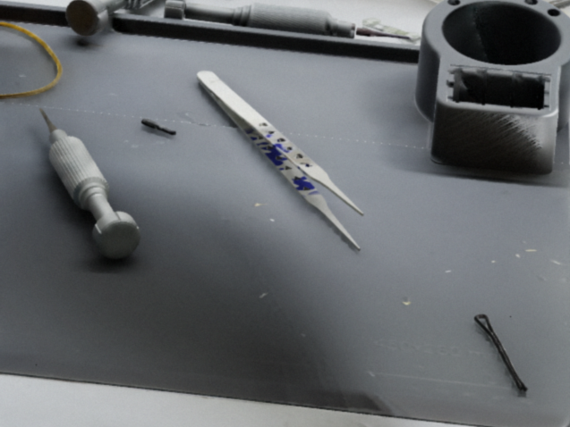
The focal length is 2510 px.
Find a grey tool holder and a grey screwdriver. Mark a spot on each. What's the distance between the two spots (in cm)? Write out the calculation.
Grey tool holder: pixel (506, 43), depth ~ 111.4 cm
Grey screwdriver: pixel (262, 12), depth ~ 113.5 cm
Difference across the image ~ 11.0 cm
Depth difference = 113.5 - 111.4 = 2.1 cm
Total distance = sqrt(difference across the image**2 + depth difference**2) = sqrt(11.0**2 + 2.1**2) = 11.2 cm
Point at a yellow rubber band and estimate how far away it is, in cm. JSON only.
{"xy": [46, 88], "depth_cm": 107.7}
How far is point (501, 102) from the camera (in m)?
1.065
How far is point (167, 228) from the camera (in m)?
0.986
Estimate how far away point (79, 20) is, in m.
1.114
